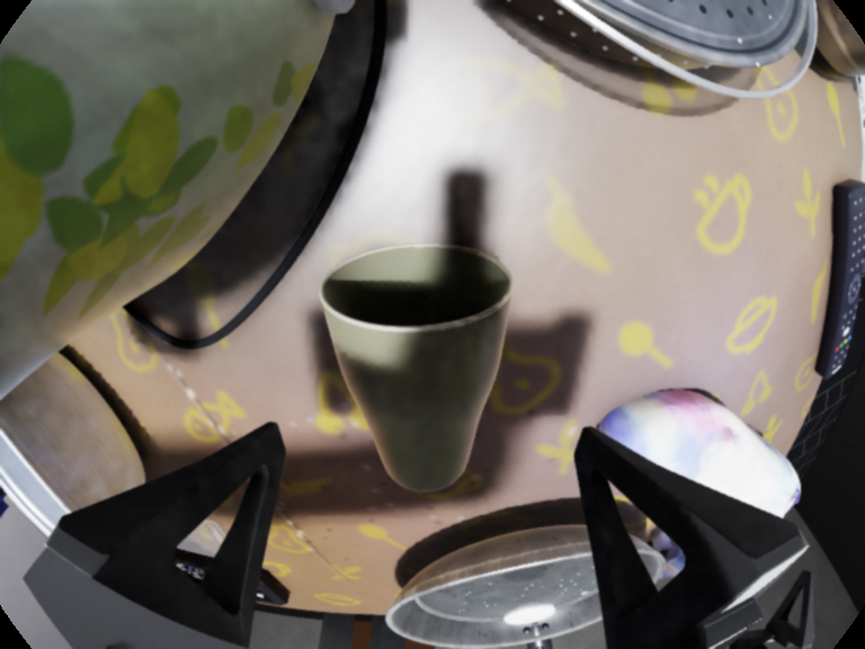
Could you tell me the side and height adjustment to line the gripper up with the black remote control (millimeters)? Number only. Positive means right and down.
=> 374, -4
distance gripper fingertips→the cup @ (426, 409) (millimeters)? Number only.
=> 21
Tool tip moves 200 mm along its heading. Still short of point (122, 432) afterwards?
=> No
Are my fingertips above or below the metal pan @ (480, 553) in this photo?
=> Above
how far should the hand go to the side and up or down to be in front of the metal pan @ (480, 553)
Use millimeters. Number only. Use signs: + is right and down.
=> 37, 173
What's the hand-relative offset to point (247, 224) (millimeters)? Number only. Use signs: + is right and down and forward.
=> -96, -57, 90
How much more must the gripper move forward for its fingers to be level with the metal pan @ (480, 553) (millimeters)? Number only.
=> 48
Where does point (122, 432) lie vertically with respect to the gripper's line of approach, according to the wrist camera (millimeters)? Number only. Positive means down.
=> 97
